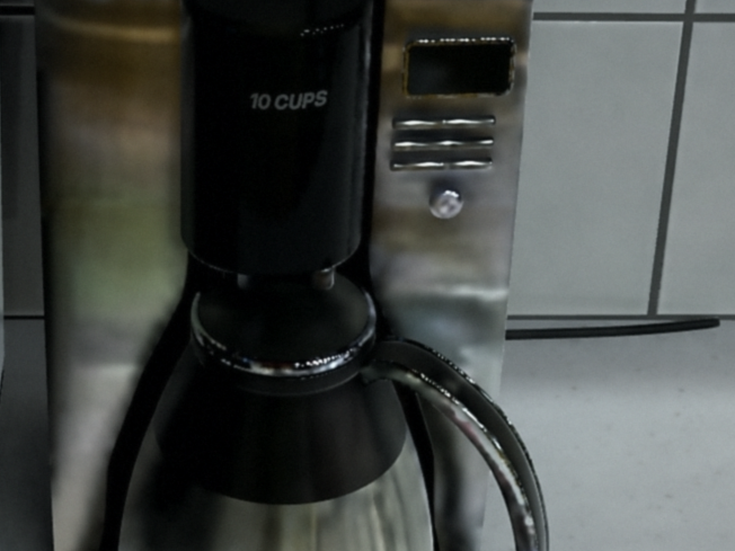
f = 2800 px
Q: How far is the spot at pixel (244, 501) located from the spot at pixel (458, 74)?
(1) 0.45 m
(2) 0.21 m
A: 2
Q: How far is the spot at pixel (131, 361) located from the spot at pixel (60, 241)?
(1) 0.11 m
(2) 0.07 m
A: 2
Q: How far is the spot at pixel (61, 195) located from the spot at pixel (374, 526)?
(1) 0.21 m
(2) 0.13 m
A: 1
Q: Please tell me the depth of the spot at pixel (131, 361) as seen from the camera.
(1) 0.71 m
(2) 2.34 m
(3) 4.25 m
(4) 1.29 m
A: 4
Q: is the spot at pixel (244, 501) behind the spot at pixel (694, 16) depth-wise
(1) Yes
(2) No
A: 2
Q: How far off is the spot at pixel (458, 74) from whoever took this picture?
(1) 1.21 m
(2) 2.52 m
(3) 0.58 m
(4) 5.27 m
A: 1
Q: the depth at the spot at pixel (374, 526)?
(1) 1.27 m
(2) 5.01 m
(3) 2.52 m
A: 1
